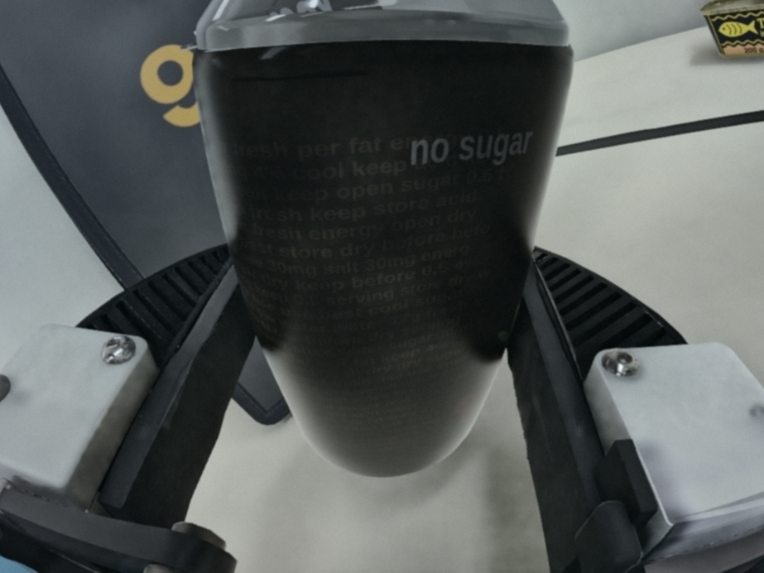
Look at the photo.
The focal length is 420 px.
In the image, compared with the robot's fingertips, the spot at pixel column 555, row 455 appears lower.
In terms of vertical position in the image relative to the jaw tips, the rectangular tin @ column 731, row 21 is further up.
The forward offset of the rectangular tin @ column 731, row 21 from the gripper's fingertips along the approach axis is 23 cm.
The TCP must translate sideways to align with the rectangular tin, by 30 cm to the right.
